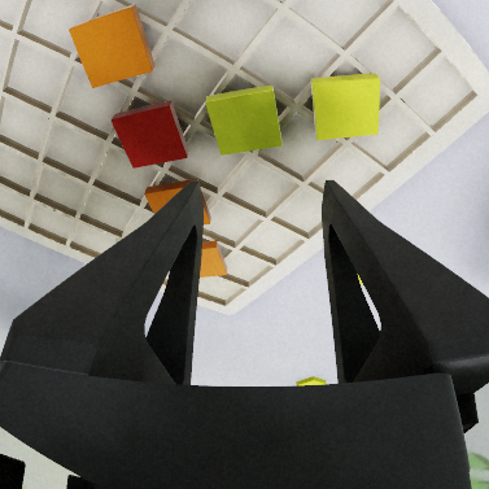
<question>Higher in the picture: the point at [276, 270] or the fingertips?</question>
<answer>the fingertips</answer>
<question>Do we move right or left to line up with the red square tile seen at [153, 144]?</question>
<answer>left</answer>
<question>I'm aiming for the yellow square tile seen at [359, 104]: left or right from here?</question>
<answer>right</answer>
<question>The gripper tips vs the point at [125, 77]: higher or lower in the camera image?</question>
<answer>lower</answer>
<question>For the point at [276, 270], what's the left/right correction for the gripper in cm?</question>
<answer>right: 0.7 centimeters</answer>
